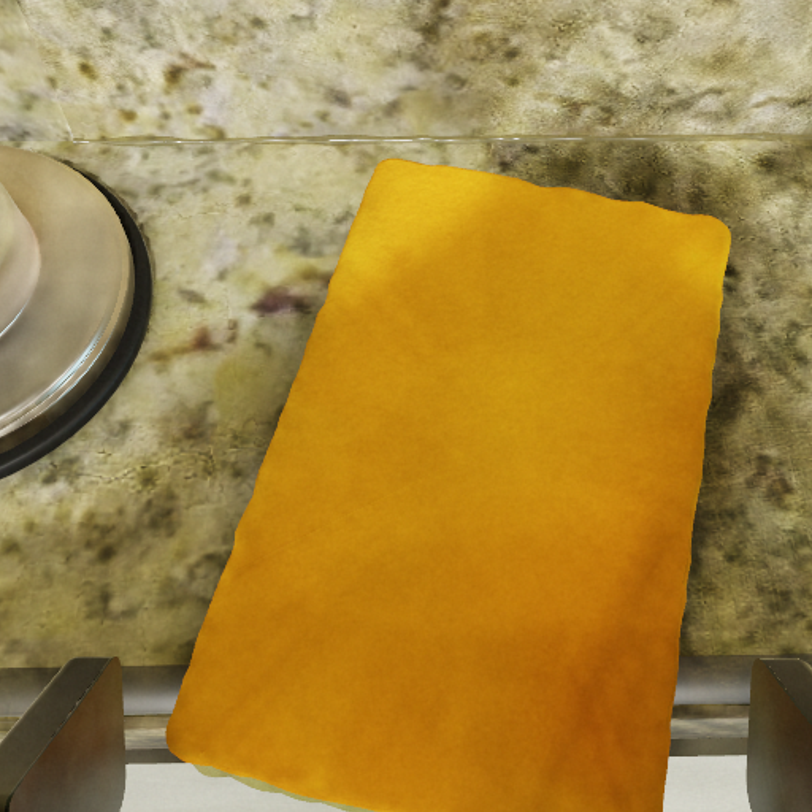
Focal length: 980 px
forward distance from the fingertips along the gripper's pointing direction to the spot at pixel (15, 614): 1.5 cm
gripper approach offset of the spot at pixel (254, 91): 7.2 cm
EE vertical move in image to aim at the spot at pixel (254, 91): Up
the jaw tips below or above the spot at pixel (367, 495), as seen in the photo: Below
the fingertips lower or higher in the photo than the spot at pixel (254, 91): Lower
